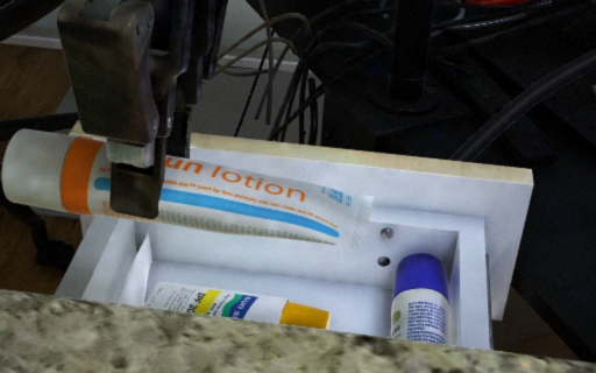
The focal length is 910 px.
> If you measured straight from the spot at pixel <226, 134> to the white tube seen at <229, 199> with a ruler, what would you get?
1653 mm
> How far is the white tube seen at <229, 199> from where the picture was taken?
378 mm
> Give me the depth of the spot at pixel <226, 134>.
2021 mm
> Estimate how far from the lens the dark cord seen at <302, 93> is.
863 mm
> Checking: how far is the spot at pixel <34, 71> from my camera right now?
2228 mm
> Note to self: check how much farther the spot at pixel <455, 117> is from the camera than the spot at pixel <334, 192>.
363 mm
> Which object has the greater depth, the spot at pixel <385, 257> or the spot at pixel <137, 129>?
the spot at pixel <385, 257>
